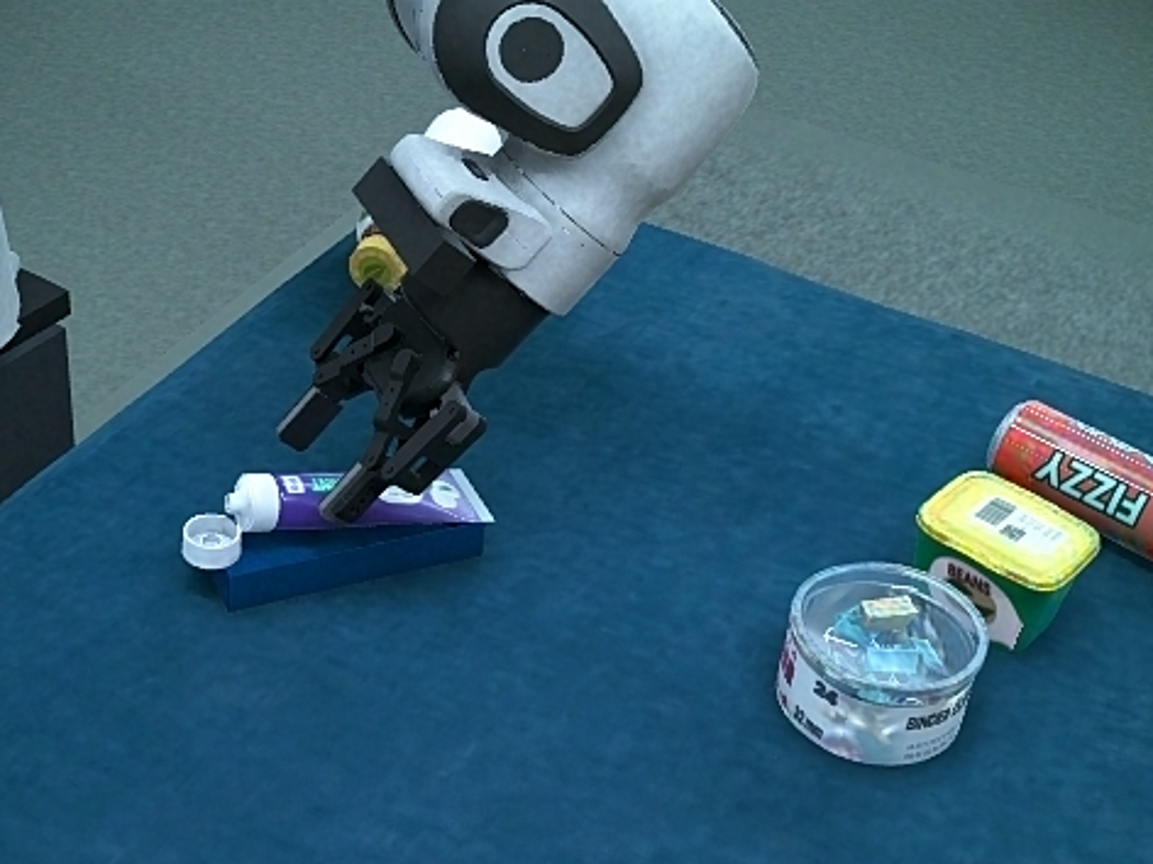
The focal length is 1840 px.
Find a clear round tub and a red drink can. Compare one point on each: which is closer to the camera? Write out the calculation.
Clear round tub: at (878, 718), depth ≈ 97.9 cm
Red drink can: at (1039, 442), depth ≈ 116.4 cm
Comparison: 97.9 < 116.4
Closer: clear round tub
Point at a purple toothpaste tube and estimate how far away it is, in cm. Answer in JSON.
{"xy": [267, 506], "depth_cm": 103.3}
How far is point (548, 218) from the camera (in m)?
0.963
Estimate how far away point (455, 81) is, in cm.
92.1
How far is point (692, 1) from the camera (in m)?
0.938
